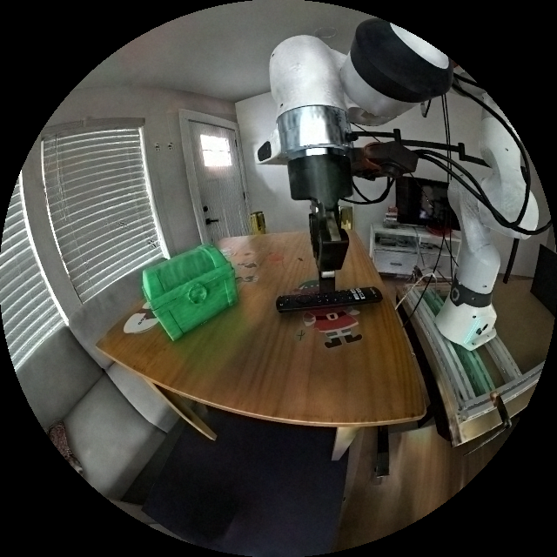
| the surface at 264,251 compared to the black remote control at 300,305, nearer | The black remote control at 300,305 |
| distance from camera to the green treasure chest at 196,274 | 25.1 centimetres |
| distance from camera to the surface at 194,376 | 18.7 centimetres |
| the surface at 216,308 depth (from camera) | 28.7 centimetres |
